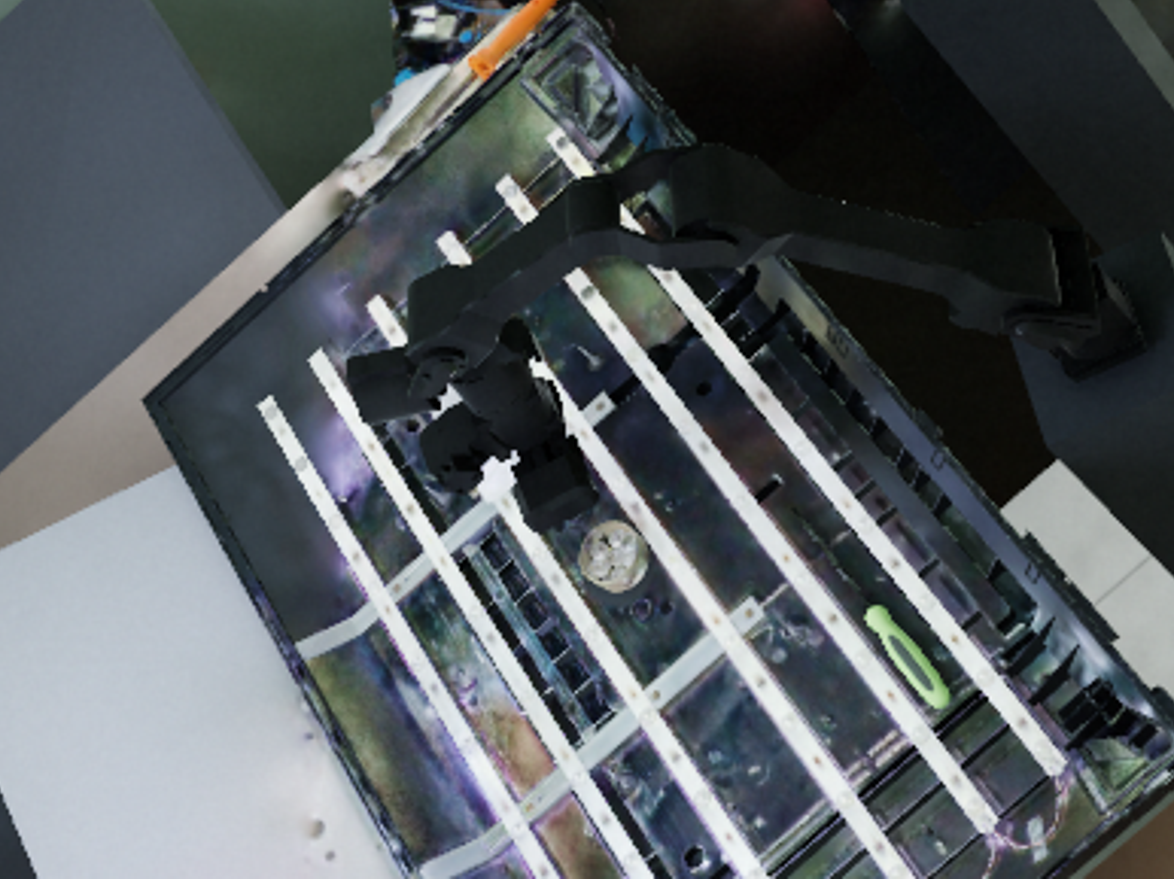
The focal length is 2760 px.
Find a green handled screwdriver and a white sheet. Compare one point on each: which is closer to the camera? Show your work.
Green handled screwdriver: at (923, 679), depth: about 208.2 cm
White sheet: at (117, 737), depth: about 238.9 cm
Depths: 208.2 < 238.9
Closer to the camera: green handled screwdriver
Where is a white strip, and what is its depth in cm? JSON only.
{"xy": [728, 354], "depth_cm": 233.6}
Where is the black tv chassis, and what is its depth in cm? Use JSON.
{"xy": [853, 399], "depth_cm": 225.8}
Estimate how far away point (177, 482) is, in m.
2.581
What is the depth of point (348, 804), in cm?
230.1
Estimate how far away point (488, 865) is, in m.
2.230
